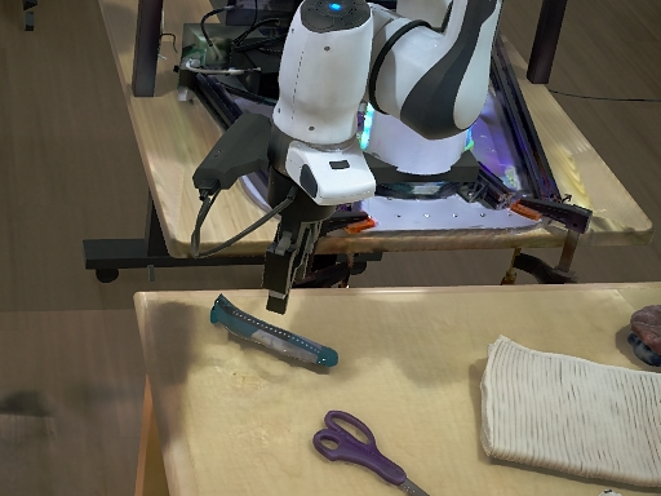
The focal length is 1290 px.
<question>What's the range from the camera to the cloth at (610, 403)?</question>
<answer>1.48 meters.</answer>
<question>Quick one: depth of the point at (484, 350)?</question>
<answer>1.54 meters.</answer>
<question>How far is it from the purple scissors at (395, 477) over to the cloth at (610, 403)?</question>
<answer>0.30 meters.</answer>
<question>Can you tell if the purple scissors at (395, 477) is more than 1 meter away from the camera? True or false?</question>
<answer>True.</answer>
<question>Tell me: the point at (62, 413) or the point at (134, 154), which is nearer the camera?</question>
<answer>The point at (62, 413).</answer>
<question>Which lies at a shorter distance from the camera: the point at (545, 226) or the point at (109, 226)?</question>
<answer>The point at (545, 226).</answer>
